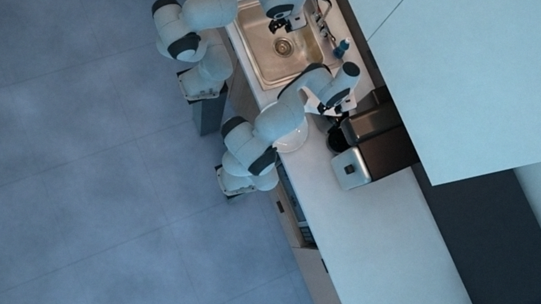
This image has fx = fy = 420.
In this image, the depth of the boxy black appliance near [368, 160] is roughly 1.8 m.
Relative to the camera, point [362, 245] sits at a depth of 2.0 m.
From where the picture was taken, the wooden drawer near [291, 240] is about 2.6 m away.
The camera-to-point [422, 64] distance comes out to 1.3 m.
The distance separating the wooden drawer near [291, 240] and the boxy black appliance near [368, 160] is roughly 1.0 m.
